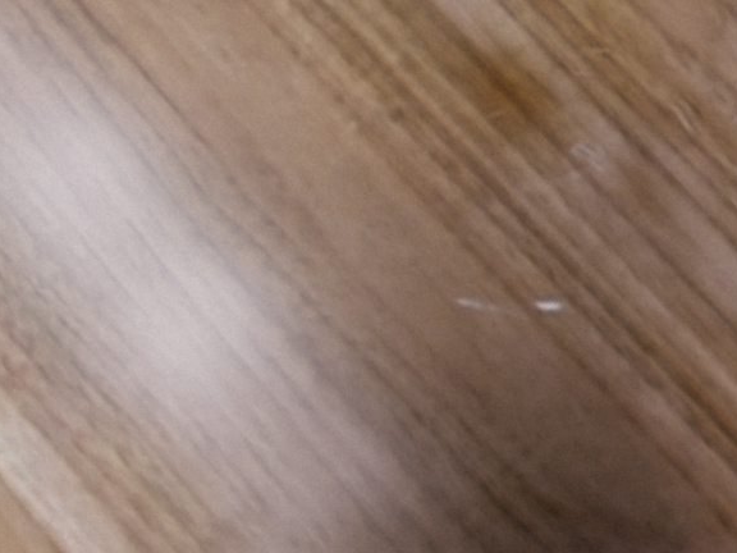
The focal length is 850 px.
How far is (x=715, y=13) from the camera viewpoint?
0.20 metres

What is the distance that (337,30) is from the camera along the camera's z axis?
0.19 meters

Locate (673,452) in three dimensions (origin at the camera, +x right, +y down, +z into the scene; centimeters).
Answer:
(6.8, 3.9, 18.9)

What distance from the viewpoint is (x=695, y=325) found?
191 millimetres

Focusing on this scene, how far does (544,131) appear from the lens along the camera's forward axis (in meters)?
0.19

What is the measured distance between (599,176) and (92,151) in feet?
0.38

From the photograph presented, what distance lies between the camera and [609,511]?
0.19 metres

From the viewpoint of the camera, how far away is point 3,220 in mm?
191

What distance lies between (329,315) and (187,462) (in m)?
0.04

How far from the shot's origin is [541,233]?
19.2 centimetres

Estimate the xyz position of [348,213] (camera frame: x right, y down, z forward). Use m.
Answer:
(-0.004, -0.014, 0.192)

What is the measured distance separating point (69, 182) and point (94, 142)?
0.034 feet

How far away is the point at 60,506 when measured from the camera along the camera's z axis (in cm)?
18.7

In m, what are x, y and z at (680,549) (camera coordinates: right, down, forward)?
(0.069, 0.061, 0.188)

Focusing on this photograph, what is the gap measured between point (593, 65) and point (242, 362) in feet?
0.34

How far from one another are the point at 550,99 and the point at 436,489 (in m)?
0.09

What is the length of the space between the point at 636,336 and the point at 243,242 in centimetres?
9.1

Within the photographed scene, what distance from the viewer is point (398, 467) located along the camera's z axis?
0.19 meters
